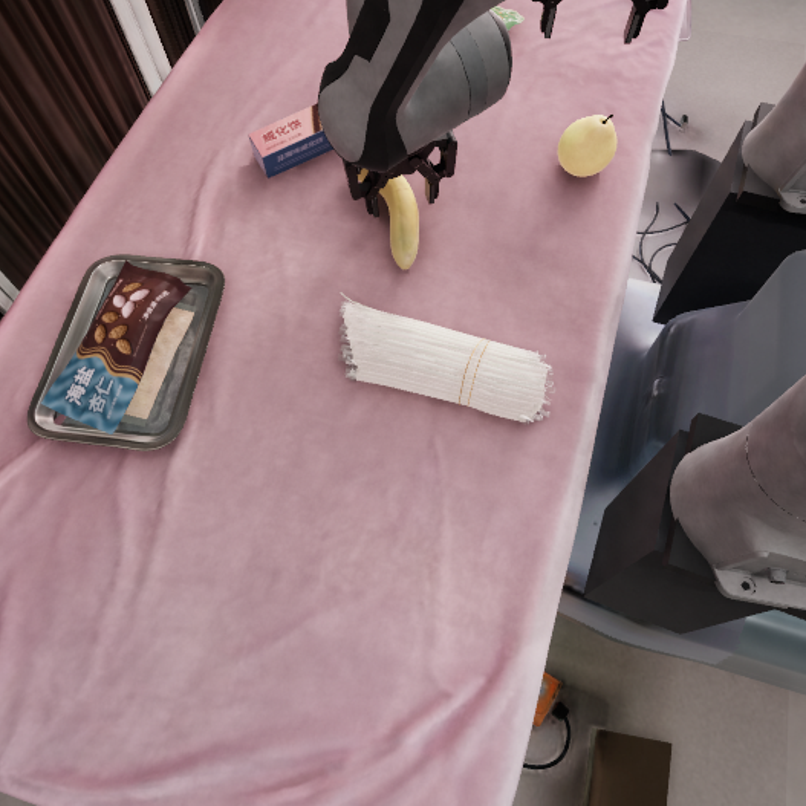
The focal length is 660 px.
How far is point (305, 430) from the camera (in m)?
0.744
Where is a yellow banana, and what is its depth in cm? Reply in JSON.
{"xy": [403, 202], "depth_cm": 84.1}
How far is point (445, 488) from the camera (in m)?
0.703
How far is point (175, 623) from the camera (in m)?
0.655
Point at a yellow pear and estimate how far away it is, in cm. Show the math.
Pixel: (586, 155)
Edges: (587, 116), (587, 175)
Size in the image = 175 - 116 = 59 px
Actual size ~ 7.3 cm
Distance = focal length * actual size / size in the image = 660 * 7.3 / 59 = 81.7 cm
